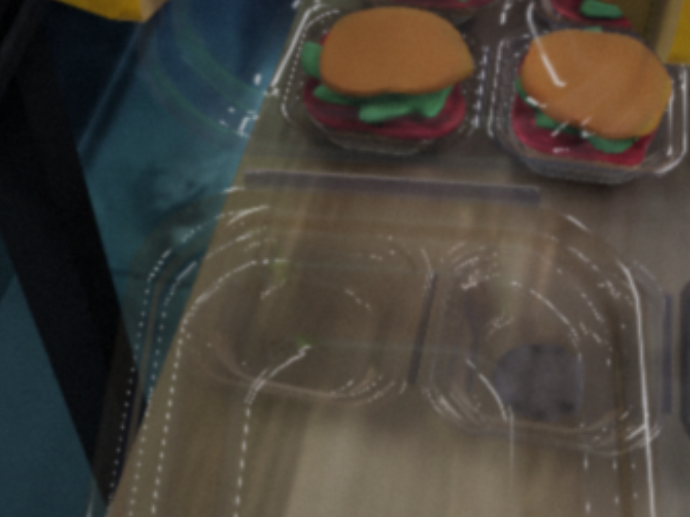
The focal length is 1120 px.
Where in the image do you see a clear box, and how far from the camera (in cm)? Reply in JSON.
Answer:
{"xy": [606, 178], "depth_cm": 45.3}

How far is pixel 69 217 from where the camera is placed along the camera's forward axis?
2.198ft

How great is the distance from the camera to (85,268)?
0.71 meters

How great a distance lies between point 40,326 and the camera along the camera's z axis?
2.477 ft

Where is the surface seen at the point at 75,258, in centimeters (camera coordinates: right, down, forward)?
(-16.7, 0.0, 69.0)

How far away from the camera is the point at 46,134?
2.024 ft

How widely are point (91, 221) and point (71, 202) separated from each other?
0.04m

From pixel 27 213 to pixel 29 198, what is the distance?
0.01 meters

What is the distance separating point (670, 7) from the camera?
0.510ft

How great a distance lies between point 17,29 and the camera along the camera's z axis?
1.695ft

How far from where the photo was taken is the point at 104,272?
75.2 centimetres

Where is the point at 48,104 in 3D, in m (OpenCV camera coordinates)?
(-0.164, -0.085, 0.614)

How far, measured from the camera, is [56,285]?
71.2 centimetres
